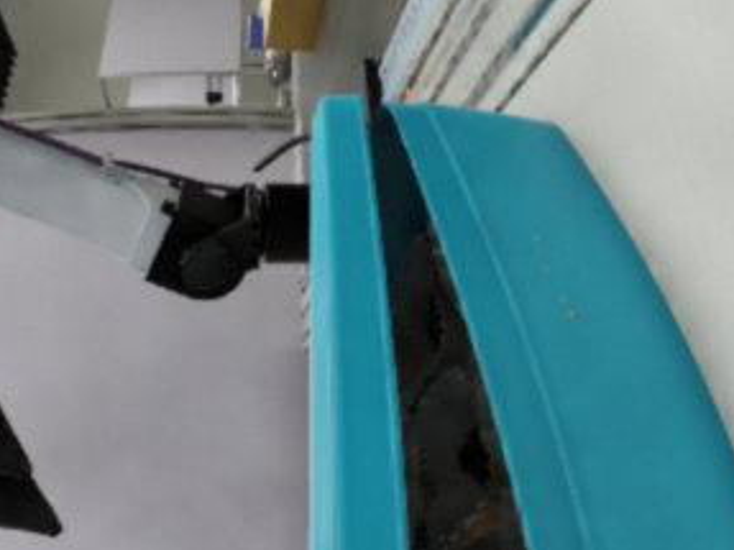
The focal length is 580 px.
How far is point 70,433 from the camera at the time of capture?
2.018 ft

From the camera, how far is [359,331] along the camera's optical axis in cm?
11.0

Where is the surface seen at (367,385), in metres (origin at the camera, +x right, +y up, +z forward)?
(0.000, -0.020, 0.102)

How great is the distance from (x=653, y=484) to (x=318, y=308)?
3.05 inches

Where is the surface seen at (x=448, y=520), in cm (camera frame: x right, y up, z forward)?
(3.4, -9.5, 21.0)

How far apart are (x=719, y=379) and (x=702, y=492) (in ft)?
0.10

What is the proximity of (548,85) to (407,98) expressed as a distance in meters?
0.15

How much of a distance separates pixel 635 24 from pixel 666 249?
65 millimetres

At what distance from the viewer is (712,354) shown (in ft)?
0.39

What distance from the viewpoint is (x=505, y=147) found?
0.547ft

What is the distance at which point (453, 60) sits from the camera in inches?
10.73

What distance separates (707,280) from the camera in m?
0.12

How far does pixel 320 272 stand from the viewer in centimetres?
12.5

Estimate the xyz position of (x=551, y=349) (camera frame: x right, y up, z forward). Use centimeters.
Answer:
(3.8, -1.4, 11.6)

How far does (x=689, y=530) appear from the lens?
0.304ft

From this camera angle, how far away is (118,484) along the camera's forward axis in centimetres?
61.2

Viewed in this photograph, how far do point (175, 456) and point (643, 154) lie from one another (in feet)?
2.07

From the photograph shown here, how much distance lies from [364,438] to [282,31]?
2.014 ft
